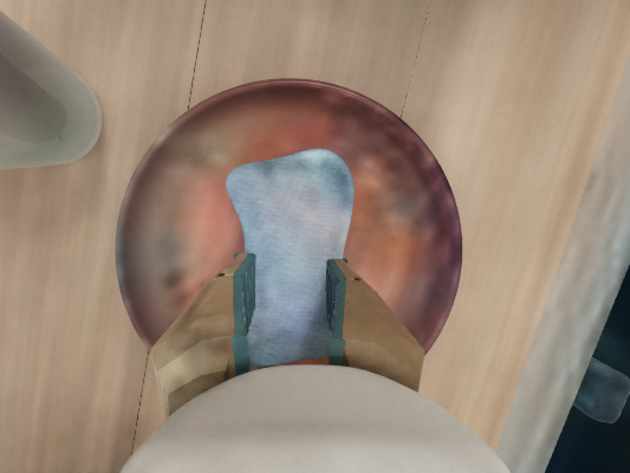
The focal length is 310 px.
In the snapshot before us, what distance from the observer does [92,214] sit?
218 millimetres

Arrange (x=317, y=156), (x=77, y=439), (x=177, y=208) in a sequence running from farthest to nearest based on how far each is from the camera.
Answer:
(x=77, y=439) > (x=177, y=208) > (x=317, y=156)

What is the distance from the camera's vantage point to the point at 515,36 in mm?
226

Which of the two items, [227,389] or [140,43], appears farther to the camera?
[140,43]

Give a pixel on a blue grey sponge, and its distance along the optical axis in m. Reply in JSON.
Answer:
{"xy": [281, 234], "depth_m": 0.176}

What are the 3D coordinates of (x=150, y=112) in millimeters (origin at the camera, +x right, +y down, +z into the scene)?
(-116, -87, 212)

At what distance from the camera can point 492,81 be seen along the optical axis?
0.23 metres

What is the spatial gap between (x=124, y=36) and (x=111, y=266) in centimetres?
16.2

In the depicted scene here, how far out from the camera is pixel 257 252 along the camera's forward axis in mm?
177

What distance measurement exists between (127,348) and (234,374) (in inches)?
7.09

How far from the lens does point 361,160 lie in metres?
0.21

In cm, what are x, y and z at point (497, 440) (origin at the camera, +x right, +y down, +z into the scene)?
(14.9, 16.9, 27.0)

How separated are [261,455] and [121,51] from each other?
255 mm

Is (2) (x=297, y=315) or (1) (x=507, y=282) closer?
(2) (x=297, y=315)

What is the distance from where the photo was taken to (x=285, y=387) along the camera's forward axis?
7.9cm

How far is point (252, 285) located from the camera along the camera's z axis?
169mm

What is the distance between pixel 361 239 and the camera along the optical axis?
0.23 m

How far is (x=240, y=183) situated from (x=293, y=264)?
5.4 centimetres
